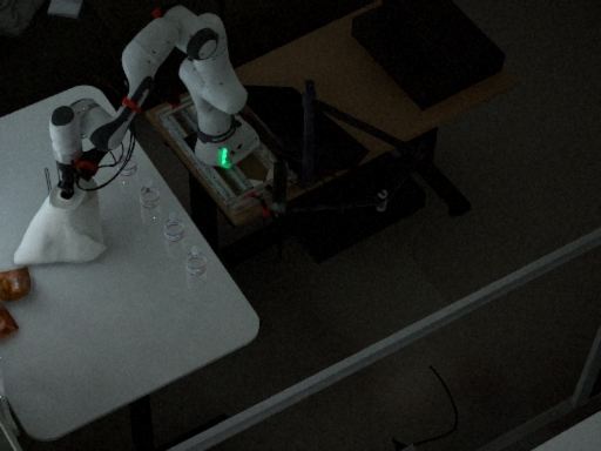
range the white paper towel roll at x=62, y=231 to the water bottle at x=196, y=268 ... 0.43 m
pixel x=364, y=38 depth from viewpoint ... 5.27 m
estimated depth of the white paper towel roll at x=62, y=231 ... 4.55 m
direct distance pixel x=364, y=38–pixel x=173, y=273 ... 1.21 m
